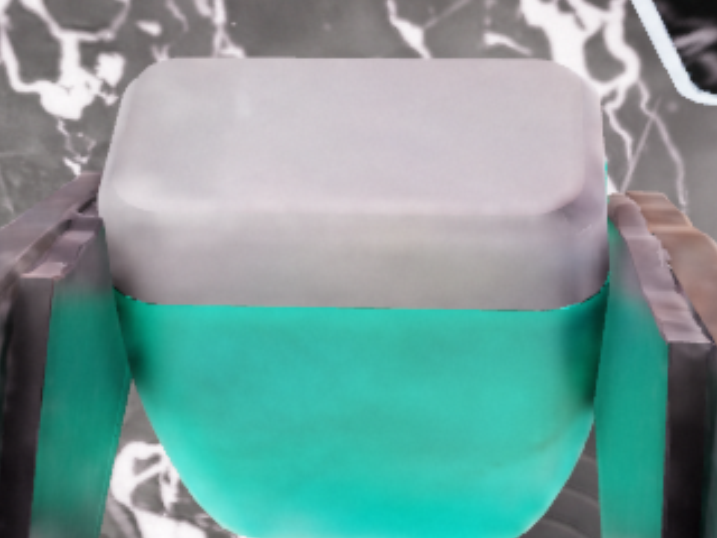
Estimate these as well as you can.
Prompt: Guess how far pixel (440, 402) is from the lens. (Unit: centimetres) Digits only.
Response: 14.7

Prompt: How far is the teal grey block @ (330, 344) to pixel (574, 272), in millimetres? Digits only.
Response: 23

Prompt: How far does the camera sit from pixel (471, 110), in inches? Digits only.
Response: 5.5

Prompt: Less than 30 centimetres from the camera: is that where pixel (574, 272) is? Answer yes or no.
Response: yes

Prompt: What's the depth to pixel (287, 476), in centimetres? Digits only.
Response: 15.8

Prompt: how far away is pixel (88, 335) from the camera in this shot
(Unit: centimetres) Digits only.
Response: 13.3

